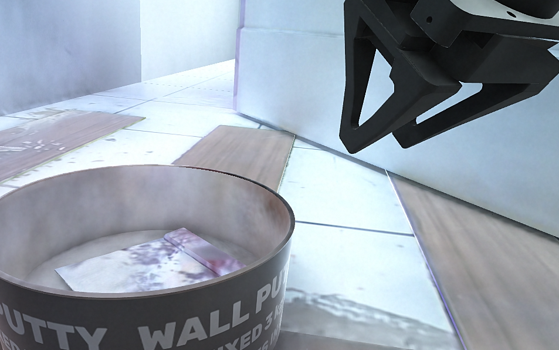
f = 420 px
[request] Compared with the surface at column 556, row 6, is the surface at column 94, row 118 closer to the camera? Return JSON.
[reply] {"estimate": false}
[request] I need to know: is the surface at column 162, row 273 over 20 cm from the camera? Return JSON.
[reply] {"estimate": true}
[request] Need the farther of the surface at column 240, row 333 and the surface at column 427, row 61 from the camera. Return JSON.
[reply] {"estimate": "surface at column 240, row 333"}
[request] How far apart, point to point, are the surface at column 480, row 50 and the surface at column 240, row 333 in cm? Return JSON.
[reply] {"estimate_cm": 16}
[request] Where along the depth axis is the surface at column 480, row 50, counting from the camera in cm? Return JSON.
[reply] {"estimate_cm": 16}
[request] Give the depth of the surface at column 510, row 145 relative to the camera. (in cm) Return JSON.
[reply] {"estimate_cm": 46}
